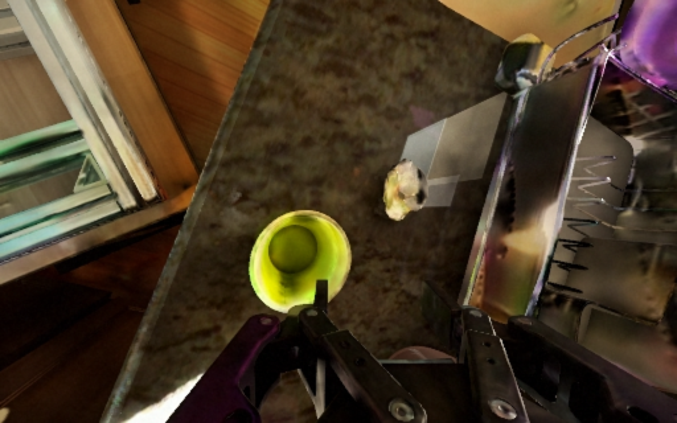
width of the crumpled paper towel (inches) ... 2.2
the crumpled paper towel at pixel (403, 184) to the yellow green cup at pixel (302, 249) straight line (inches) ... 5.2
